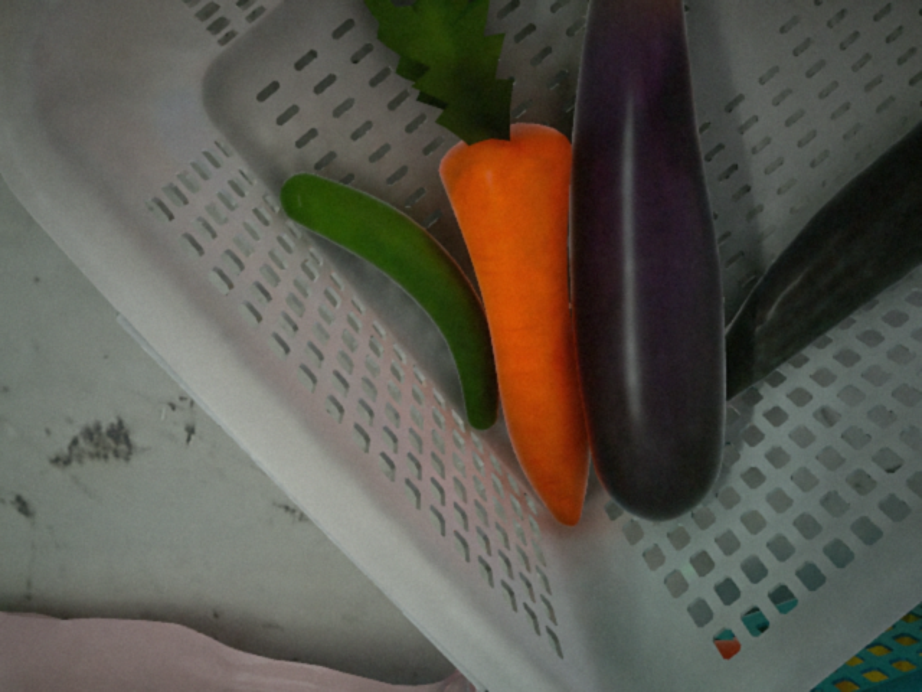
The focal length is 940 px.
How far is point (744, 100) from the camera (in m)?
0.321
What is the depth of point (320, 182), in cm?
28.3
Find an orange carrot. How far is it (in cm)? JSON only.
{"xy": [503, 232], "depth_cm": 27.4}
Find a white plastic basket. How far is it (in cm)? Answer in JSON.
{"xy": [81, 130], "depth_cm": 19.9}
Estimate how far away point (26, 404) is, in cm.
30.1
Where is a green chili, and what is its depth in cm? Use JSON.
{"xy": [373, 228], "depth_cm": 28.7}
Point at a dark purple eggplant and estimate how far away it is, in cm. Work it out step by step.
Pixel: (672, 430)
Opposite edges: (570, 264), (718, 255)
Apparent size = √((718 - 570)² + (264 - 255)²) = 148 px
Physical size ≈ 4.5 cm
Depth = focal length × physical size / apparent size = 940 × 4.5 / 148 = 28.6 cm
